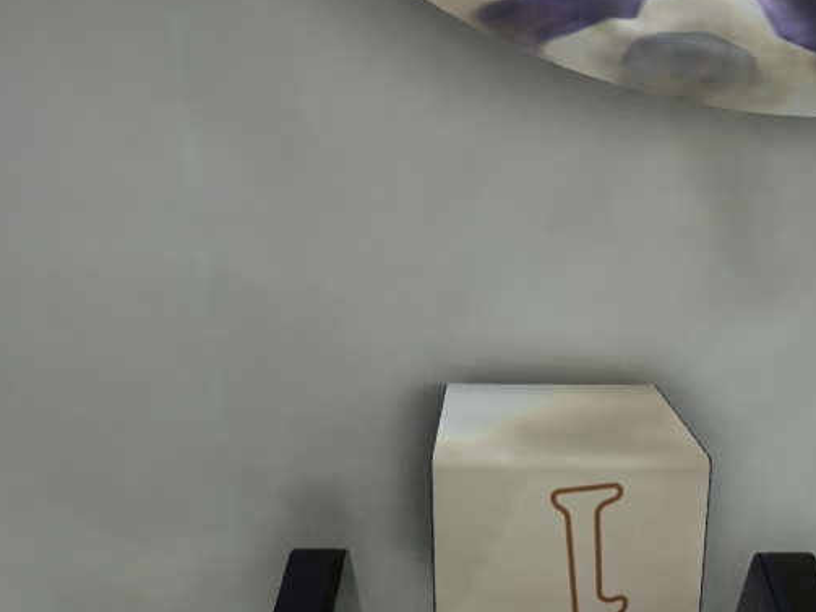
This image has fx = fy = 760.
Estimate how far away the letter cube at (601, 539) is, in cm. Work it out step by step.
True span ≈ 3.0 cm
Opposite edges: (431, 539), (707, 539)
Span in the image = 707 - 431 = 276 px
Depth = focal length · true span / span in the image = 760 · 3.0 / 276 = 8.3 cm
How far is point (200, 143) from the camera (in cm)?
10.1
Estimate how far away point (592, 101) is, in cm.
10.0
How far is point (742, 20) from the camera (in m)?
0.065
